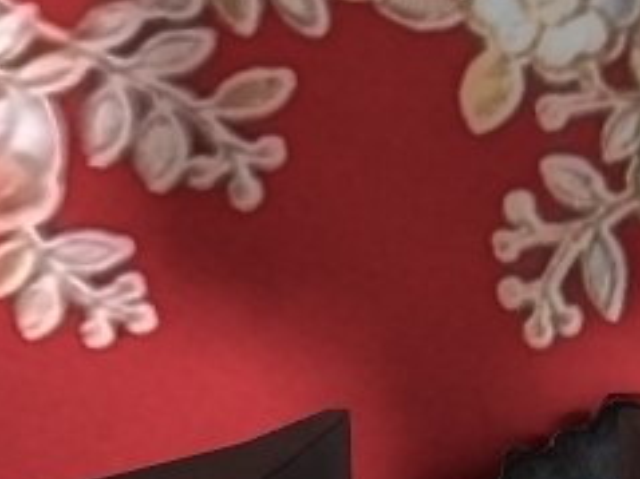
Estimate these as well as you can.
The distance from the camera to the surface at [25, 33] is 26 cm.
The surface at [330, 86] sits 26 cm from the camera.
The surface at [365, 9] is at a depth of 25 cm.
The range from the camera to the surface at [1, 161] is 27 cm.
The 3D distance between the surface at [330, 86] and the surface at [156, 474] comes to 12 cm.
